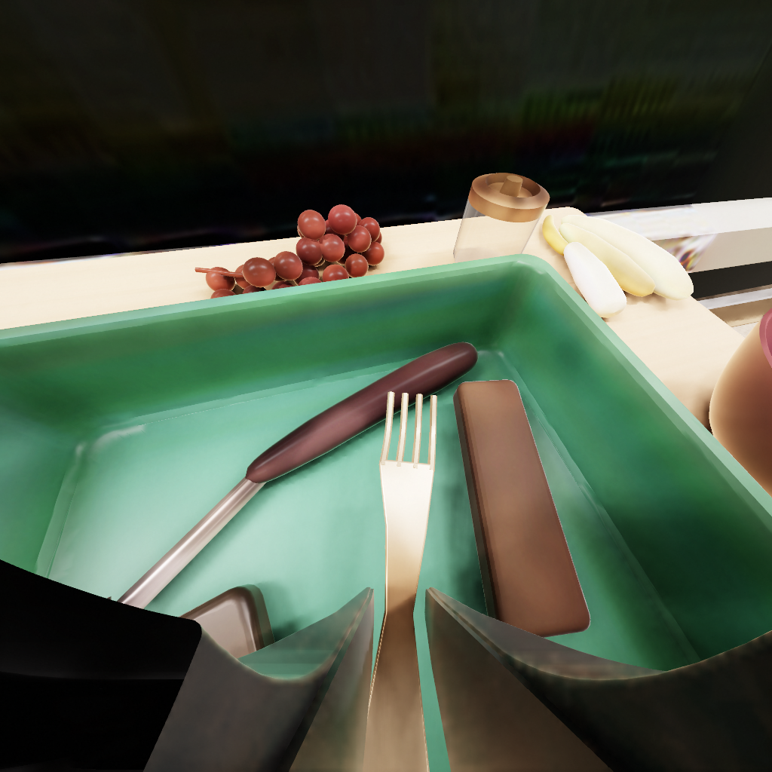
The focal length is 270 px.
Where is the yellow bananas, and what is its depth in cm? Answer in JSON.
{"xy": [635, 258], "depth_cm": 26.5}
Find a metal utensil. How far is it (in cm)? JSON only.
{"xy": [390, 728], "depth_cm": 7.6}
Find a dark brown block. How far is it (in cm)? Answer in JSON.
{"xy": [534, 563], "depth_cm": 11.5}
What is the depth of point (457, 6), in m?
0.283
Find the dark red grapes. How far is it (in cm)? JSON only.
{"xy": [359, 232], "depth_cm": 23.1}
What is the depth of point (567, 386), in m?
0.165
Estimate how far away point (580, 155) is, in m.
0.443
